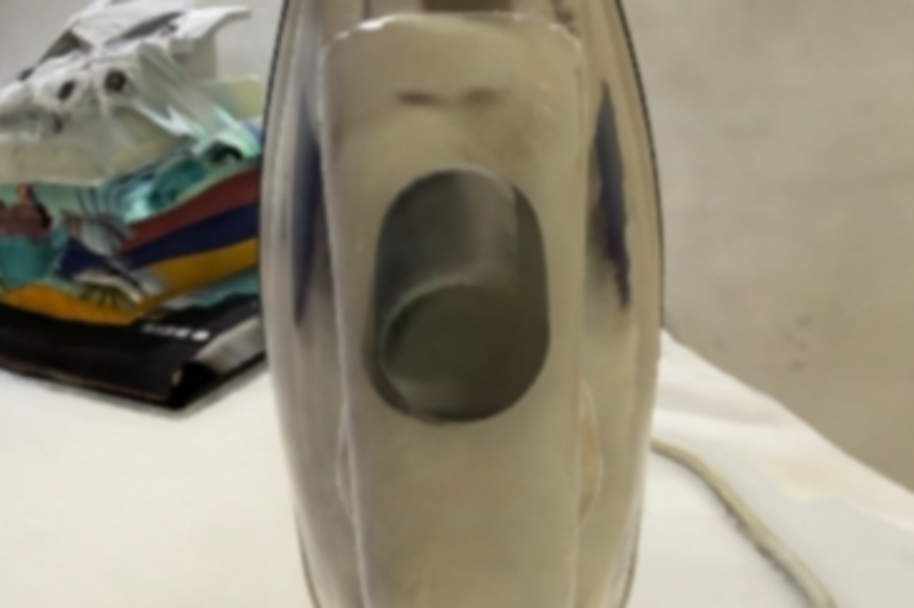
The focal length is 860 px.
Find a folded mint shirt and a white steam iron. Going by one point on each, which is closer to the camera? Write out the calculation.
Folded mint shirt: at (136, 199), depth ~ 46.4 cm
White steam iron: at (510, 456), depth ~ 7.8 cm
Compare the depths: 7.8 < 46.4
Closer to the camera: white steam iron
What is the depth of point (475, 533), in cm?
7.8
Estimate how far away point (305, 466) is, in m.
0.165
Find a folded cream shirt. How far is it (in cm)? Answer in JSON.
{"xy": [99, 149], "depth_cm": 47.4}
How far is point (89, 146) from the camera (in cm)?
47.5
